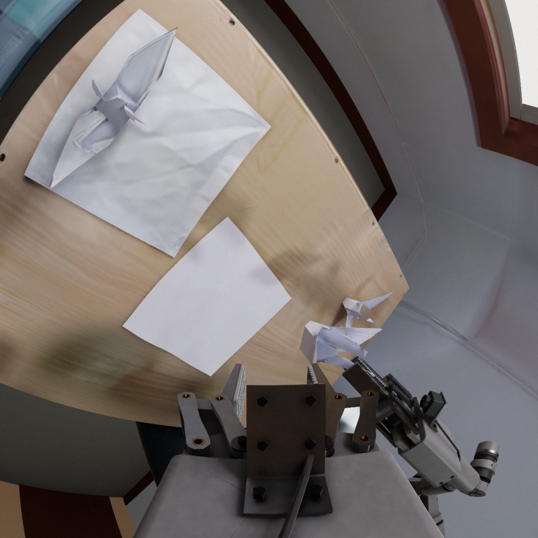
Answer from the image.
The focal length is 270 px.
> What's the forward offset of the origami crane at <333, 340> from the fingertips along the tool axis?
about 80 millimeters
> From the fingertips, how far forward (along the gripper axis) is the spot at pixel <92, 361>?
about 117 millimeters
> tool tip to the white paper square at <193, 291>, distance please
about 205 millimeters
> How far are you from the spot at pixel <132, 235>? Measure from the fingertips.
about 225 millimeters
> How much more must the gripper move forward for its fingers to be level with the spot at pixel <121, 236>?
about 87 millimeters
> If you want to line up with the origami crane at <333, 340>, is it a left or a right move?
right
> What would it take, sideways and vertically, for the arm to point at the spot at pixel <121, 236>?
left by 178 millimeters; up by 118 millimeters
> What direction, left or right, puts the gripper in line with the spot at pixel <92, 361>?
left
